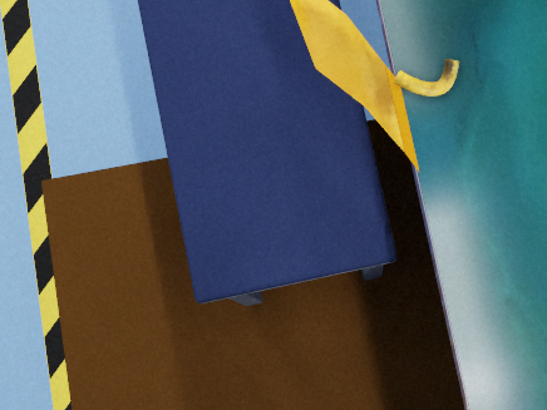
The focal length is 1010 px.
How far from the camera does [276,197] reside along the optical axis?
1235 mm

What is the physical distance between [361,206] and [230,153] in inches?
6.88

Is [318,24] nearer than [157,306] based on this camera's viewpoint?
Yes

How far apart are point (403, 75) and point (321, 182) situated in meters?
0.314

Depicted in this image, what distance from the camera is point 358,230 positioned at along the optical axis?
48.04 inches

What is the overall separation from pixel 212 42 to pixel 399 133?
0.408m

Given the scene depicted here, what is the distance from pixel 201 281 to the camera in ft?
4.031

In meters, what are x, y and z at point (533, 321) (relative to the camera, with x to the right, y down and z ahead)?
(0.234, 0.105, 0.902)

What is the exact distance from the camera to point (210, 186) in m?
1.245

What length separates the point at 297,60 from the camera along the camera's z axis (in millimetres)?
1259

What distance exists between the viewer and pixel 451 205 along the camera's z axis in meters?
0.924

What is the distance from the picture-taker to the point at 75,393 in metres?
1.673

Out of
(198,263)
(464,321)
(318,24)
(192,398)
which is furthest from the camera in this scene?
(192,398)

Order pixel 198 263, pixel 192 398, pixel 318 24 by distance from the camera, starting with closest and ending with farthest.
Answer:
pixel 318 24 < pixel 198 263 < pixel 192 398

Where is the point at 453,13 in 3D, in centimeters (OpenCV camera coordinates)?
(17.0, -18.2, 95.1)

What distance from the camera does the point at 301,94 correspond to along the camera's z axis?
49.28 inches

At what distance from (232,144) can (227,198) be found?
0.221ft

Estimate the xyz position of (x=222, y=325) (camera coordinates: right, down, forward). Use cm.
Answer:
(-8.3, 19.8, 166.7)

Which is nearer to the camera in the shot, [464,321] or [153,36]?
[464,321]

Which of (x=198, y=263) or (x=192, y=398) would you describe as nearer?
(x=198, y=263)

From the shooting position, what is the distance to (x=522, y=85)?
935 millimetres

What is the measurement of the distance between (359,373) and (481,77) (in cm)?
80.0

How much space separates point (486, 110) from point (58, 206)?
972 mm
